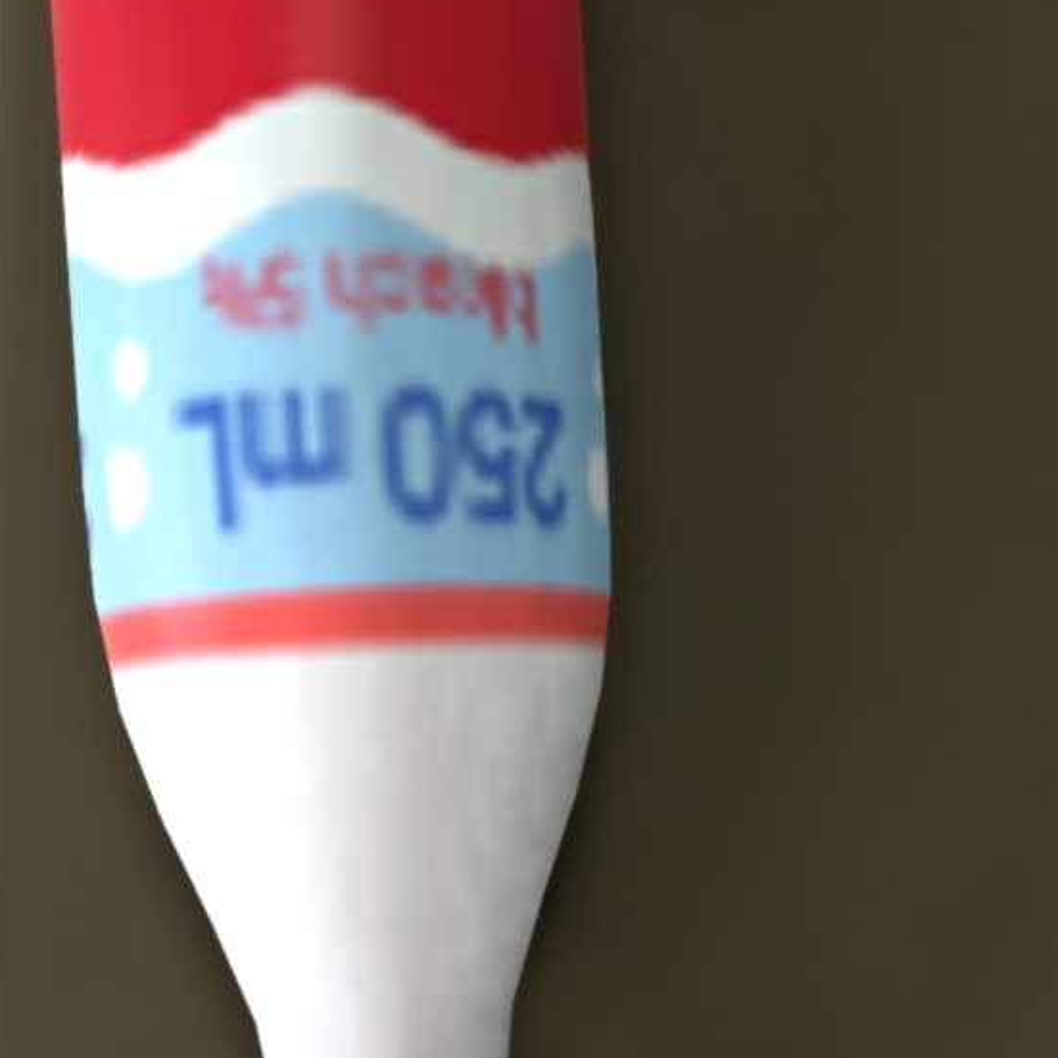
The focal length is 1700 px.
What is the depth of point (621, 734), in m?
0.170
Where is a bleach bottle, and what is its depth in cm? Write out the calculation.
Location: (306, 765)
Edge pixels: (94, 589), (610, 557)
Span in pixels = √((610 − 94)² + (589 − 557)²) = 517 px
True span ≈ 4.2 cm
Depth = focal length × true span ÷ span in pixels = 1700 × 4.2 ÷ 517 = 13.8 cm
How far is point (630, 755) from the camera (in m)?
0.170
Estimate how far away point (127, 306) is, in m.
0.133
